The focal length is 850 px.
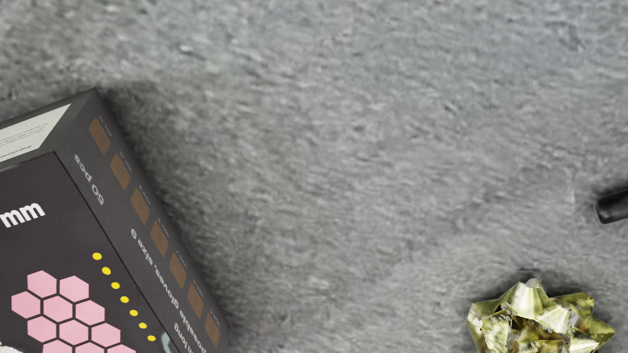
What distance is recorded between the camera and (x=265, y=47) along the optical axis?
0.335 m

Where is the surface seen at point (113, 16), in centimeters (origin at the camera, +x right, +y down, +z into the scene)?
(-7.7, -6.2, 33.0)

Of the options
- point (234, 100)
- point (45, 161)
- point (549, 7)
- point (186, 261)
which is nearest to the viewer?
point (45, 161)

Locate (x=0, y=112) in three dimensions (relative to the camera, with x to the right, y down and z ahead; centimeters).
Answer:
(-12.9, -2.7, 35.4)

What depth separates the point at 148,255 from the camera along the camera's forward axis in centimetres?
33.8

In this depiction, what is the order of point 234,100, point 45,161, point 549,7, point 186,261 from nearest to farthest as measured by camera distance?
point 45,161
point 549,7
point 234,100
point 186,261

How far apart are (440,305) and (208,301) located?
0.105m

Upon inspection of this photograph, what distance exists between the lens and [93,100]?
339 millimetres

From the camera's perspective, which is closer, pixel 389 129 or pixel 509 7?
pixel 509 7

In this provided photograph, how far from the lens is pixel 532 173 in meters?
0.353

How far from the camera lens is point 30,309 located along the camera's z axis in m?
0.327

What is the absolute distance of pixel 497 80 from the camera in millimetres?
336

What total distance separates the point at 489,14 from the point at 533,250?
0.110 meters

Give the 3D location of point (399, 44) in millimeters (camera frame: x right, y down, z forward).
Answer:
(34, -51, 331)

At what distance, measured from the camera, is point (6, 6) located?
0.330 metres

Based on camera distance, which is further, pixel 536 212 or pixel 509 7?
pixel 536 212

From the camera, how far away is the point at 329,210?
1.209 feet

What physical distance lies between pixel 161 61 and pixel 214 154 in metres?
0.044

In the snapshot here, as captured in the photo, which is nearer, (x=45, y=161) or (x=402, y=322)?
(x=45, y=161)

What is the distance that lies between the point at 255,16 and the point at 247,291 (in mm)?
129

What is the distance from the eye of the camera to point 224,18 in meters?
0.330

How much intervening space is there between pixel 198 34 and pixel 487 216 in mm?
142

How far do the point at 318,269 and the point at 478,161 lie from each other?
8.7cm
